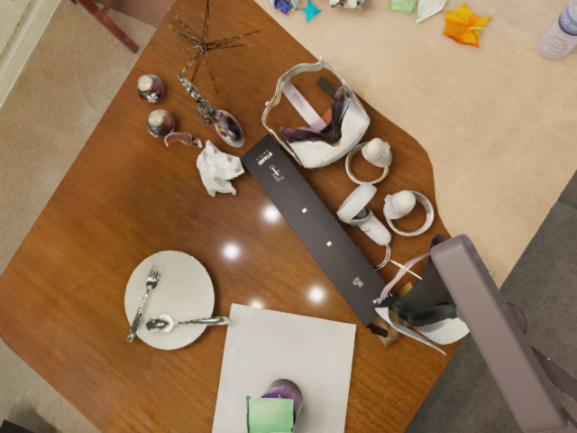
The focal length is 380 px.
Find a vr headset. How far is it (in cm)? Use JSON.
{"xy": [338, 131], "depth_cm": 77.3}
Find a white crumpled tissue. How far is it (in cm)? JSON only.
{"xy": [212, 165], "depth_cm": 87.7}
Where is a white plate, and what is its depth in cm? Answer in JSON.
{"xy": [183, 292], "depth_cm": 88.9}
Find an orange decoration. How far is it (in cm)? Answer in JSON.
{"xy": [465, 36], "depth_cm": 83.4}
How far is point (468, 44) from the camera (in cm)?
83.5
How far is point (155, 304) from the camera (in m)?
0.899
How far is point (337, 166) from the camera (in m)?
0.861
